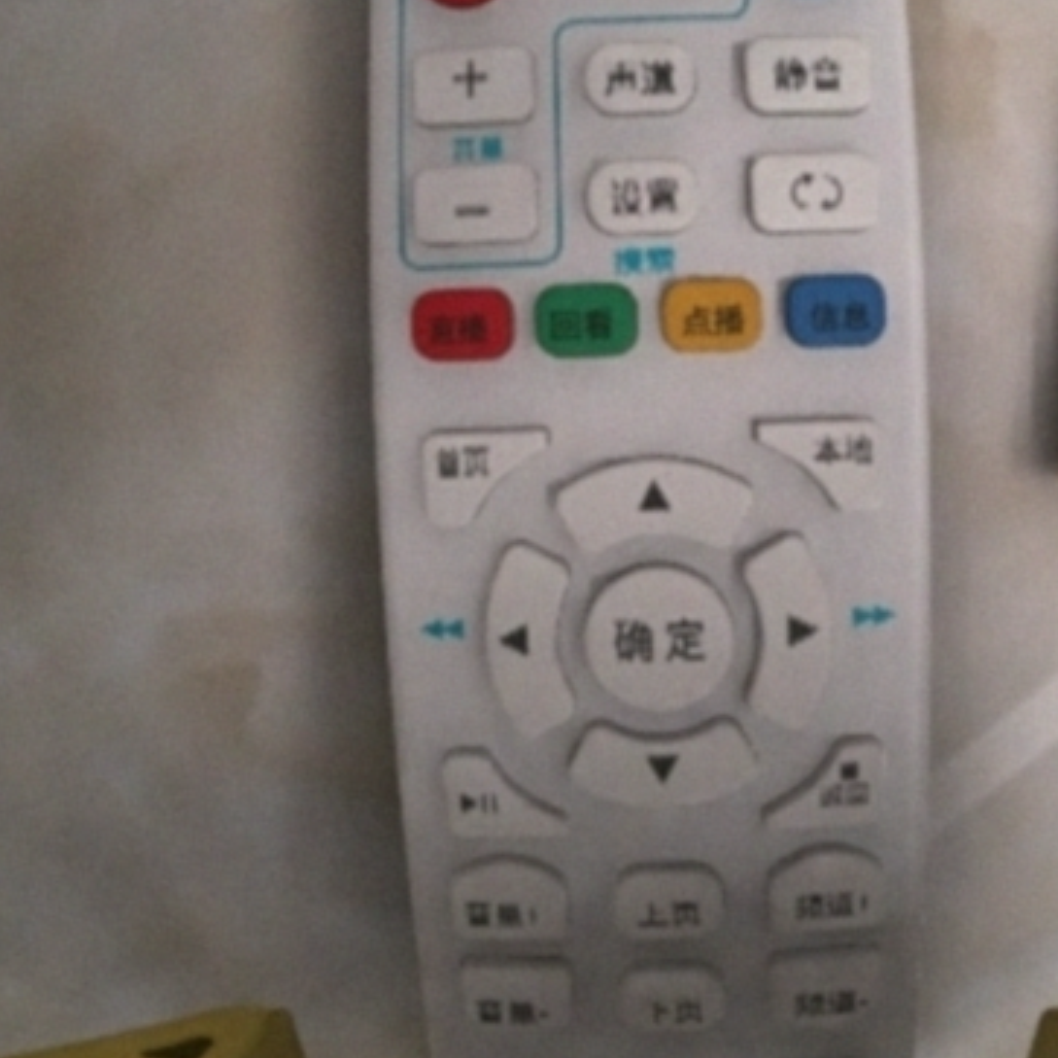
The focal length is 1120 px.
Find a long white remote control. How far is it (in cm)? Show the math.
Location: (677, 960)
Edges: (379, 527), (929, 510)
Span in the image = sqrt((929 - 379)**2 + (527 - 510)**2) = 550 px
Actual span ~ 4.7 cm
Depth = focal length * actual span / span in the image = 1120 * 4.7 / 550 = 9.6 cm
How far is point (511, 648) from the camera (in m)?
0.092
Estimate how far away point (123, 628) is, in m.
0.112
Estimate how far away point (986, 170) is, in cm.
11.0
